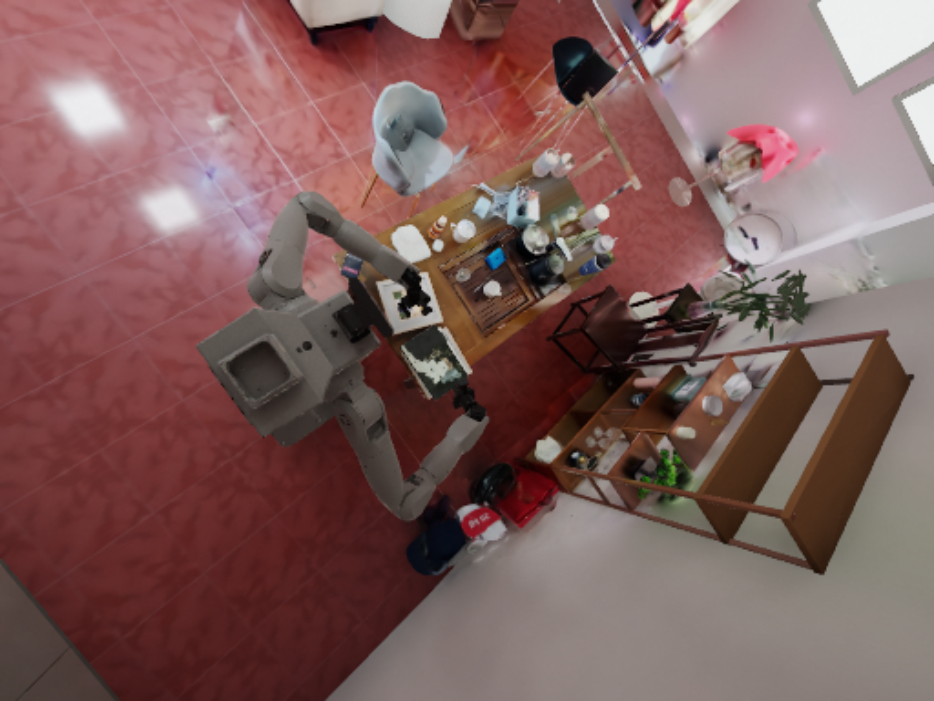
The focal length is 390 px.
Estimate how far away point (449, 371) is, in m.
1.843
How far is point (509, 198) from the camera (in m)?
2.167
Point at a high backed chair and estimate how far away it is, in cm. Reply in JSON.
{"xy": [608, 320], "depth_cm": 272.0}
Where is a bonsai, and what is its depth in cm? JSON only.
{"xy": [646, 466], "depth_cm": 197.3}
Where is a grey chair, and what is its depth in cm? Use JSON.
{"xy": [418, 152], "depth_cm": 236.6}
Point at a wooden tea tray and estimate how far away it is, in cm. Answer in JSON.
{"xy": [511, 291], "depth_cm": 217.4}
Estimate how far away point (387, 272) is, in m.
1.509
